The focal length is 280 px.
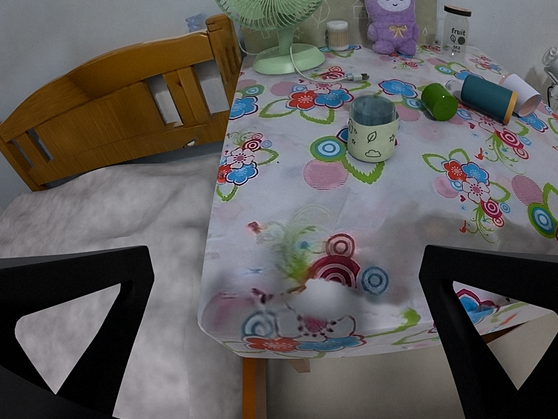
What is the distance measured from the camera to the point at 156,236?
24.30 inches

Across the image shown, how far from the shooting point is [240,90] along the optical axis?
1.827 ft

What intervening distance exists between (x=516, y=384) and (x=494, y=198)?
3.041 feet

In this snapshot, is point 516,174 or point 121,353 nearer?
point 121,353

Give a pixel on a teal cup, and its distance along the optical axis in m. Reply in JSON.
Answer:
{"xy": [493, 93], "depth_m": 0.350}

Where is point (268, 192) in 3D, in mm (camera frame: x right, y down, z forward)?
(-13, -22, 348)

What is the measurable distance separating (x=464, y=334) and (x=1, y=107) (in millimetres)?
1494

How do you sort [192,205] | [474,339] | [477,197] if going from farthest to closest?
[192,205]
[477,197]
[474,339]

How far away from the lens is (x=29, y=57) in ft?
1.951

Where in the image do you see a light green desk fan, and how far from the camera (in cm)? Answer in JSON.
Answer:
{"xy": [243, 3], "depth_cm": 41.7}

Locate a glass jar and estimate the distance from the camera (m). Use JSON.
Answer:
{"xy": [457, 27], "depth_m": 0.475}

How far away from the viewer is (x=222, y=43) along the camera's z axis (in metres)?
0.622

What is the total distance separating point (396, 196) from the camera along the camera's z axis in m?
0.312

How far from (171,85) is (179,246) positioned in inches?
18.95

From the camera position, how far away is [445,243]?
0.853 ft

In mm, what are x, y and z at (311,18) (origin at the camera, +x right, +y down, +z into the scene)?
(87, -520, 626)

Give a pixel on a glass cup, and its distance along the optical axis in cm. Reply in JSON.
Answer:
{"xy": [379, 138], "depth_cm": 32.0}

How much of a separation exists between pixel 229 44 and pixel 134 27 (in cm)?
31.9

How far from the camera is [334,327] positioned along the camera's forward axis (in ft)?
0.755

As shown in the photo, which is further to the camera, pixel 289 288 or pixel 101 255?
pixel 289 288

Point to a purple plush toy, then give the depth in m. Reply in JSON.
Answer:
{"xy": [390, 34], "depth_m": 0.559}

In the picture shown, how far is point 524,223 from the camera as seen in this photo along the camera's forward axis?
249mm
